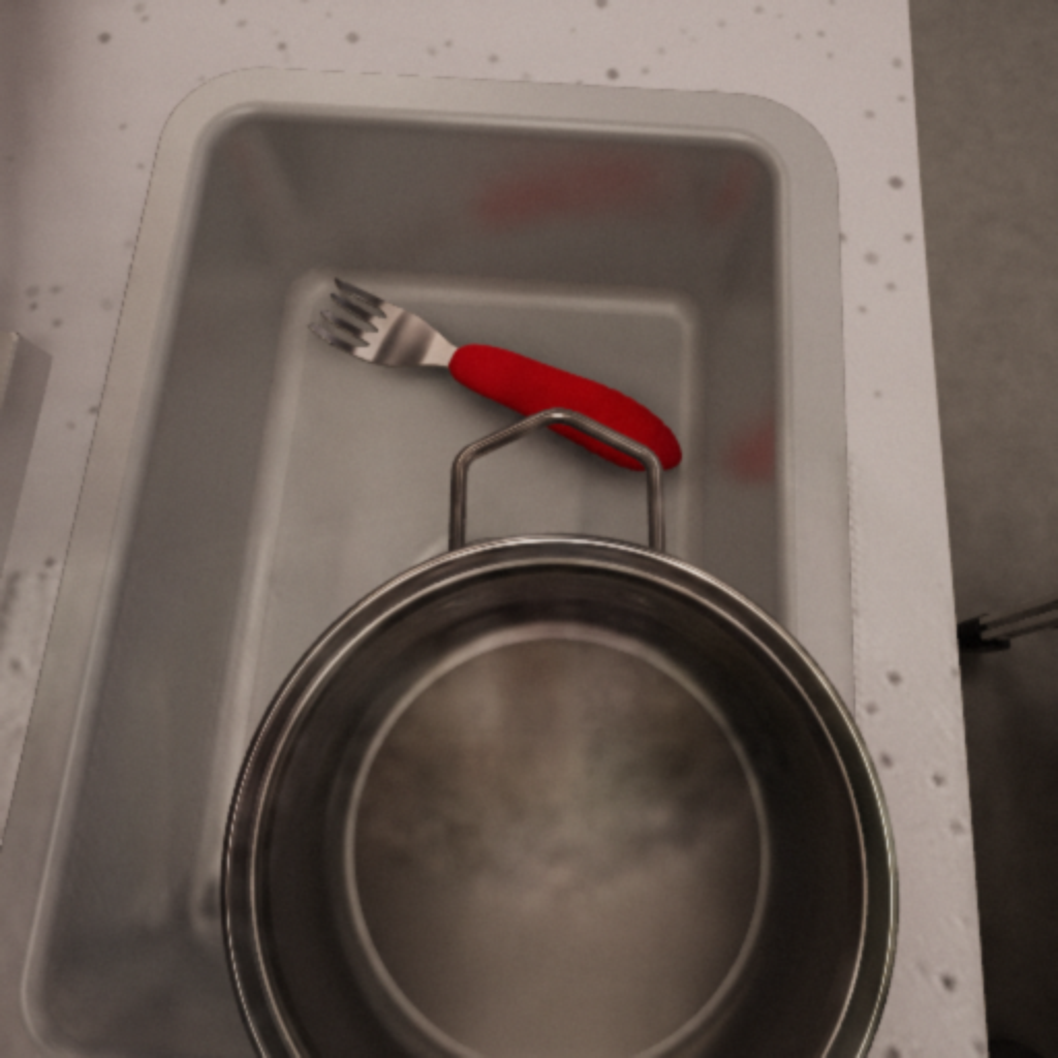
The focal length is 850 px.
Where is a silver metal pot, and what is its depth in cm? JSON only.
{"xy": [703, 784], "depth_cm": 15.6}
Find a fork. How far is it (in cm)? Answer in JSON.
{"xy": [406, 331], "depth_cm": 29.0}
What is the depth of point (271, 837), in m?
0.133
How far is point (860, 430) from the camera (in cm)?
21.2
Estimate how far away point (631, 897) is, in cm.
15.1
